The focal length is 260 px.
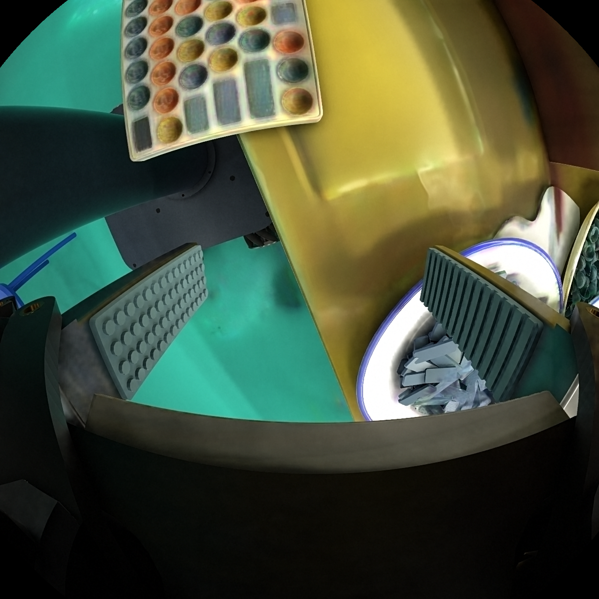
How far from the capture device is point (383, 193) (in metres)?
0.142

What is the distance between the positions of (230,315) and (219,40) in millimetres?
1025

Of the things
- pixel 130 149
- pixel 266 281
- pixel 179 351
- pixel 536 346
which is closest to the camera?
pixel 536 346

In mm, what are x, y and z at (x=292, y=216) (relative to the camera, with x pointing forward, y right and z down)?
(150, -4, -49)

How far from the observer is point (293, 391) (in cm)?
128.6

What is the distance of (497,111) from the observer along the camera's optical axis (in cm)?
10.8

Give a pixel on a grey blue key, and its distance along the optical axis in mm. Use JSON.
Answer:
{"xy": [423, 353], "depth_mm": 165}

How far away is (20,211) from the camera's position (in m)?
0.110

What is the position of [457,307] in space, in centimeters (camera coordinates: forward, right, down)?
(6.9, 4.8, 0.2)

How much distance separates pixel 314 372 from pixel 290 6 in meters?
1.255

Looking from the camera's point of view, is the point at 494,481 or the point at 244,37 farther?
the point at 244,37

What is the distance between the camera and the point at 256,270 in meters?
0.968

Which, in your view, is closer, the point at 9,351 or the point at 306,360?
the point at 9,351

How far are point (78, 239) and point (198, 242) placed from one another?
0.802 metres

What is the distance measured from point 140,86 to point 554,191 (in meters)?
0.303

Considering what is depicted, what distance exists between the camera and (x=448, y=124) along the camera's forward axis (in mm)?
118

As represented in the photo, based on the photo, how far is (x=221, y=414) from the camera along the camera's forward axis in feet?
4.588

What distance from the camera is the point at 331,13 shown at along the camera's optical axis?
0.086 meters
